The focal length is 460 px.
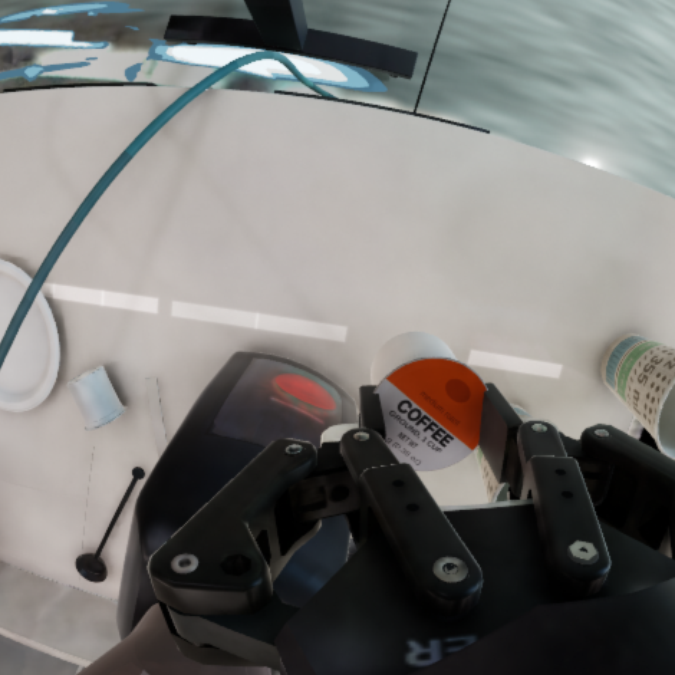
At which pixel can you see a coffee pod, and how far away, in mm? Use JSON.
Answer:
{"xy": [424, 434], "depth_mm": 161}

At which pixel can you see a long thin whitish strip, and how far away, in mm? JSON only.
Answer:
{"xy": [151, 394], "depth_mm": 397}

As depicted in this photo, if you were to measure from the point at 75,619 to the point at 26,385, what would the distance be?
11.84 inches

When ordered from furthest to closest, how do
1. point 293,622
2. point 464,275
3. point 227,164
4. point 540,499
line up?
point 464,275 → point 227,164 → point 540,499 → point 293,622

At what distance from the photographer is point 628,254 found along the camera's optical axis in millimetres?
360

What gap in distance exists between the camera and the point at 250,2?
2.246 feet

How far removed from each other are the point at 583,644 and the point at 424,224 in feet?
1.14

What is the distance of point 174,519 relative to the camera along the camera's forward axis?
0.629 feet

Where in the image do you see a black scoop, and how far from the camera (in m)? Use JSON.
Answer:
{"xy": [89, 570], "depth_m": 0.465}

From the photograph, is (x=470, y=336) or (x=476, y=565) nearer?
(x=476, y=565)

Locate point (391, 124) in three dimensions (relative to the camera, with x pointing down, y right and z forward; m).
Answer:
(-0.166, 0.041, 0.334)

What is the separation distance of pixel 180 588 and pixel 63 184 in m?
0.39

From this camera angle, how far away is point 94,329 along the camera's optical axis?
1.253ft

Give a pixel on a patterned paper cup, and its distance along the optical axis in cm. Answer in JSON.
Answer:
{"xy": [671, 395], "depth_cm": 35.0}

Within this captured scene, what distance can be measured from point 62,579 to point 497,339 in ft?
1.98

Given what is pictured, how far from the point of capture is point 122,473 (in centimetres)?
42.6

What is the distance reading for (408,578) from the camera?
73 mm

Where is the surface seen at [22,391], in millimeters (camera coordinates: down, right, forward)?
(52, -324, 398)

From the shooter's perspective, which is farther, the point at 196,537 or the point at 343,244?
the point at 343,244

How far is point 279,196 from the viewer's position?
1.151ft

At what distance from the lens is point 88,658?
389mm
